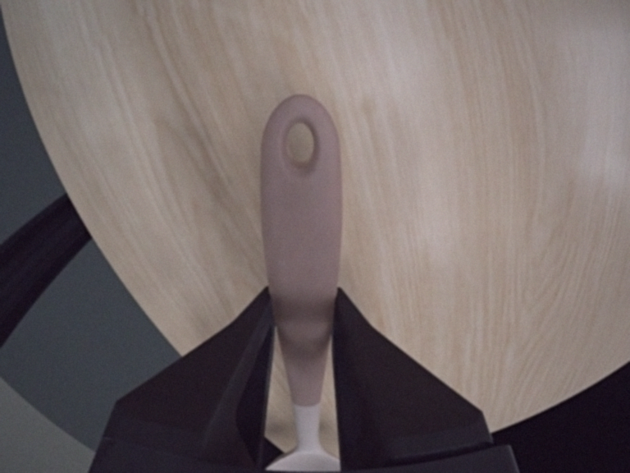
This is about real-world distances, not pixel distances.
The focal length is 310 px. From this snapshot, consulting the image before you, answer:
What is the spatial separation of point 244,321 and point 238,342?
0.038ft

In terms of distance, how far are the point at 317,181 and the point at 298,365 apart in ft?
0.242

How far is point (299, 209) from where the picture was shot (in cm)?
8.2

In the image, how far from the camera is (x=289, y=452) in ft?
0.635

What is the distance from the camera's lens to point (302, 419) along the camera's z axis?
13.8cm

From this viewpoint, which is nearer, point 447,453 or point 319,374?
point 447,453

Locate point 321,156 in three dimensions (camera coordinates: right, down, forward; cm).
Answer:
(0.2, -2.0, 7.6)

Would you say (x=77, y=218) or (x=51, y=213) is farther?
(x=77, y=218)

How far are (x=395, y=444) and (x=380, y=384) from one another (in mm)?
16

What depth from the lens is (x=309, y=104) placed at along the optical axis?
7.1cm

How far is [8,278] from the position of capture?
0.270 metres

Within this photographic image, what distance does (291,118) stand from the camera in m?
0.072

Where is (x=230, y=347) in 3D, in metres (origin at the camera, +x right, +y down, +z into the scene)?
(-0.019, 0.025, 0.065)

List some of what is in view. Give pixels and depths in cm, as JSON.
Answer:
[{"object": "beige ladle", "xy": [304, 225], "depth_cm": 8.4}]

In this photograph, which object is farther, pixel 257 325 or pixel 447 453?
pixel 257 325

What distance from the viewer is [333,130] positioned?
75 mm

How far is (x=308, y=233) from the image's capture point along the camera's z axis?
85mm

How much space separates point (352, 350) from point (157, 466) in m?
0.049
